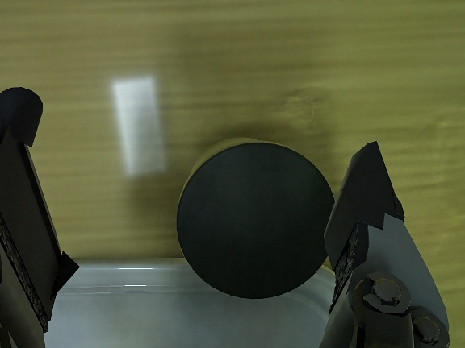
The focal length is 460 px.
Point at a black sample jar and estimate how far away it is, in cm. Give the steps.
Pixel: (272, 230)
Endpoints: (243, 297), (264, 141)
Apparent size = √((264 − 243)² + (297 − 141)²) = 157 px
True size ≈ 6.2 cm
Depth = focal length × true size ÷ apparent size = 460 × 6.2 ÷ 157 = 18.2 cm
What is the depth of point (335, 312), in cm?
10.0
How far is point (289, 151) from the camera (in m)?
0.172
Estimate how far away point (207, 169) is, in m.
0.172
